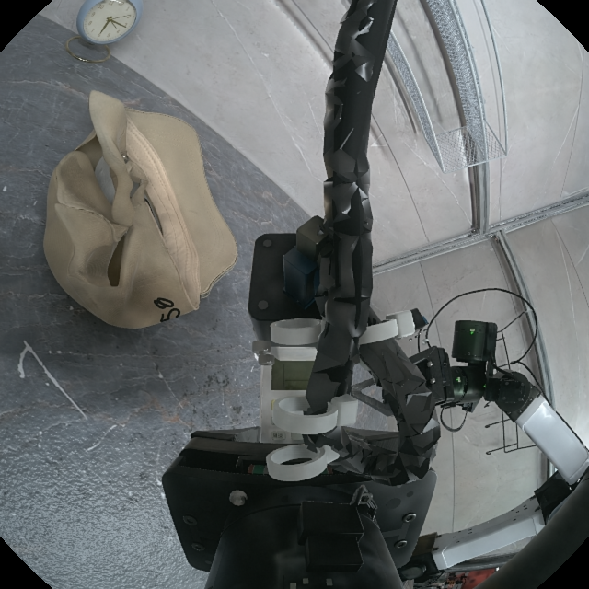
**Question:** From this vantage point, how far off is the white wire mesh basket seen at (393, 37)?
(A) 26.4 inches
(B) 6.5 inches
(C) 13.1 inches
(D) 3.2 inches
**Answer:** B

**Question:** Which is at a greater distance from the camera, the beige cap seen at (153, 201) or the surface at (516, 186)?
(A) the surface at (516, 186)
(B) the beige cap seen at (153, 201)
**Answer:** A

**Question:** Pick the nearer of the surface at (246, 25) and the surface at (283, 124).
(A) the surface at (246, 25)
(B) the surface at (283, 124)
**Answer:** A

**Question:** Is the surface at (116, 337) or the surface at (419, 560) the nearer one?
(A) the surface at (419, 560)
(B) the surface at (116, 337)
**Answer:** B

